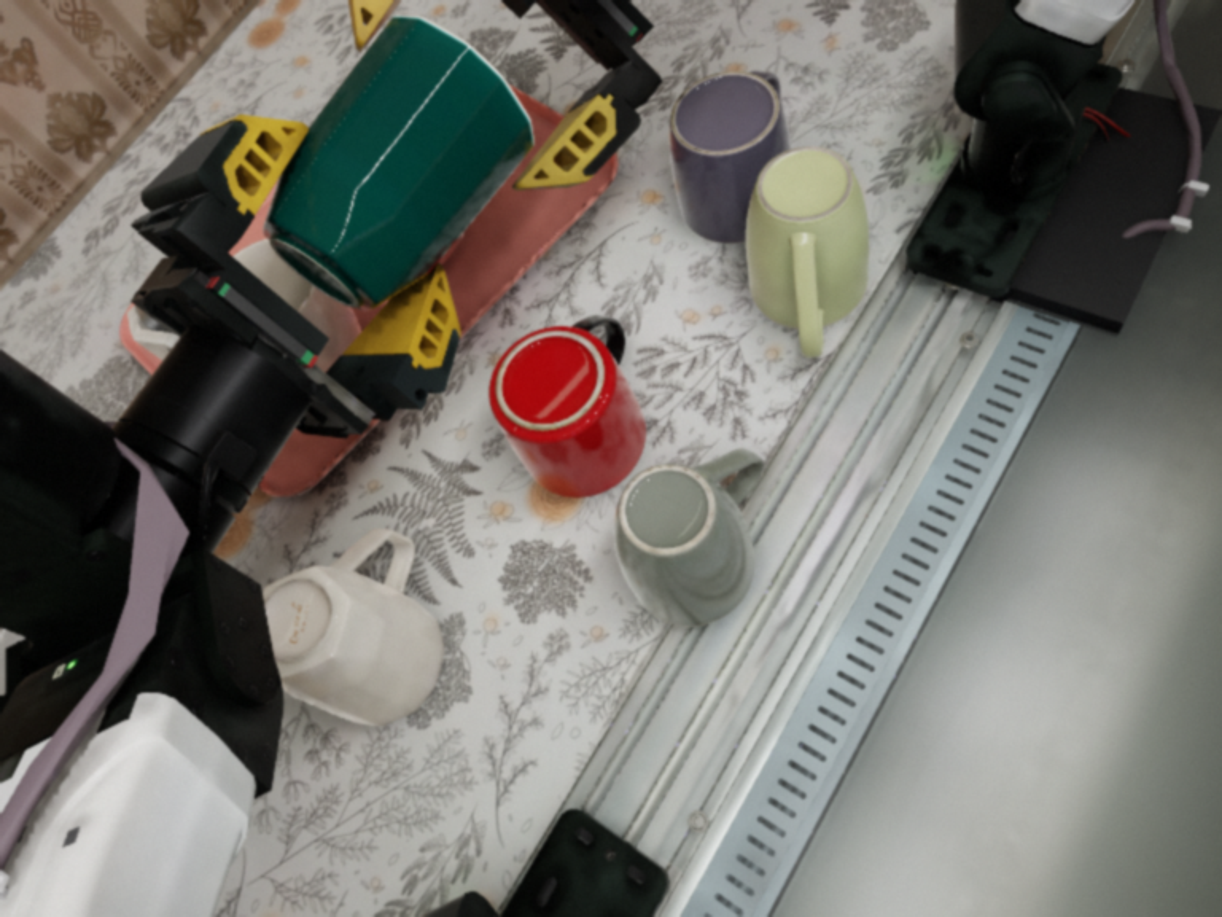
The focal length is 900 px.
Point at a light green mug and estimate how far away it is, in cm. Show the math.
Pixel: (829, 280)
Edges: (807, 146), (807, 358)
Size in pixels = 358 - 146 = 212 px
Actual size ≈ 13.1 cm
Depth = focal length · actual size / size in pixels = 900 · 13.1 / 212 = 55.6 cm
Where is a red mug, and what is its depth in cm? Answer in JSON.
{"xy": [591, 405], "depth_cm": 53.6}
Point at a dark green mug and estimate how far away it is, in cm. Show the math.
Pixel: (404, 169)
Edges: (304, 280), (482, 57)
Size in pixels = √((482 - 304)² + (280 - 57)²) = 285 px
Actual size ≈ 12.8 cm
Depth = focal length · actual size / size in pixels = 900 · 12.8 / 285 = 40.4 cm
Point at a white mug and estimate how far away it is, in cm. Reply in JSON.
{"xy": [342, 653], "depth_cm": 48.8}
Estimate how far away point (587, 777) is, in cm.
53.6
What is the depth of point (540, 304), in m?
0.681
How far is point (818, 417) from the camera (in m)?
0.605
